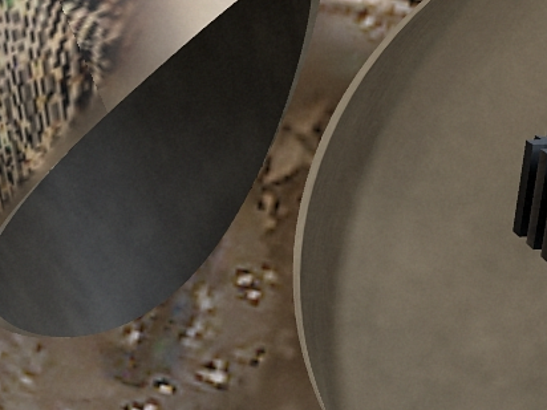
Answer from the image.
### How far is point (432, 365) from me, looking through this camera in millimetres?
145

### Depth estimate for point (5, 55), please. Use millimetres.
121

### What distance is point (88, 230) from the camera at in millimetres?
192

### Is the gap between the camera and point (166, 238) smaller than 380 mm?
yes

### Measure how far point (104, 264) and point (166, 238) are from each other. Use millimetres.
18

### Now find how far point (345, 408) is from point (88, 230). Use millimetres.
81

